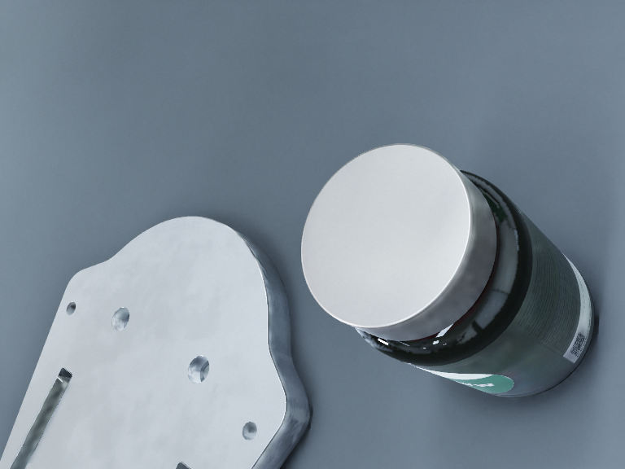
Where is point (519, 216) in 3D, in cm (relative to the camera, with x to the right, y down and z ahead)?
(6.2, -0.5, 20.5)

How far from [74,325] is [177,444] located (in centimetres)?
11.6

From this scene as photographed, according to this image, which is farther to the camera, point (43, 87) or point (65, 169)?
point (43, 87)

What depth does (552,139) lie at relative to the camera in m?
0.299

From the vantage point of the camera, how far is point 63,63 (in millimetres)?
561

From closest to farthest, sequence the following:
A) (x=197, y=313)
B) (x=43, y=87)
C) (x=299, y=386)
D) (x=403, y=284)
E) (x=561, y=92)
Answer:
(x=403, y=284)
(x=561, y=92)
(x=299, y=386)
(x=197, y=313)
(x=43, y=87)

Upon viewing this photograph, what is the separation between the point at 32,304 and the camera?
480 mm

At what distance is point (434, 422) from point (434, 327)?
11.4 centimetres

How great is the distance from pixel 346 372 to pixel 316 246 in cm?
13.2

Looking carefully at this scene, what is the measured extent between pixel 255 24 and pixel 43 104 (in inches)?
8.69

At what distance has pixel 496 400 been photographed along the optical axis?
0.910 feet

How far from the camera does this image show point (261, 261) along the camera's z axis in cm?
35.2

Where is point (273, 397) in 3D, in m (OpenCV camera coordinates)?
(-0.018, 0.074, 0.313)

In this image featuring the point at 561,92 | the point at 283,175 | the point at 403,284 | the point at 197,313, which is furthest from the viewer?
the point at 283,175

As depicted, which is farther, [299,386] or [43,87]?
[43,87]

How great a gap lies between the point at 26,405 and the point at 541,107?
32.7cm

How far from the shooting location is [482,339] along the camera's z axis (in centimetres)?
19.8

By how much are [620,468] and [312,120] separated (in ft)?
0.753

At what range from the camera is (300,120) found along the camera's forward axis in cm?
38.9

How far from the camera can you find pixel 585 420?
0.841 feet

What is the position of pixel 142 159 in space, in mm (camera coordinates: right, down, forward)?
(-113, -50, 460)

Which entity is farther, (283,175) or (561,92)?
(283,175)

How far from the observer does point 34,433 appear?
0.392 m
